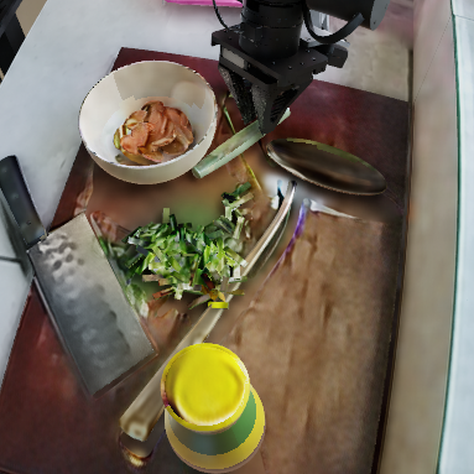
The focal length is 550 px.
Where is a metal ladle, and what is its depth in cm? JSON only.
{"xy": [285, 154], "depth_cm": 57.7}
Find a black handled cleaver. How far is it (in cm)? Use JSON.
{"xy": [102, 308], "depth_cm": 52.9}
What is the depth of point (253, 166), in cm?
58.0
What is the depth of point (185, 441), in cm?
30.7
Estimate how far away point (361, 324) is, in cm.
52.7
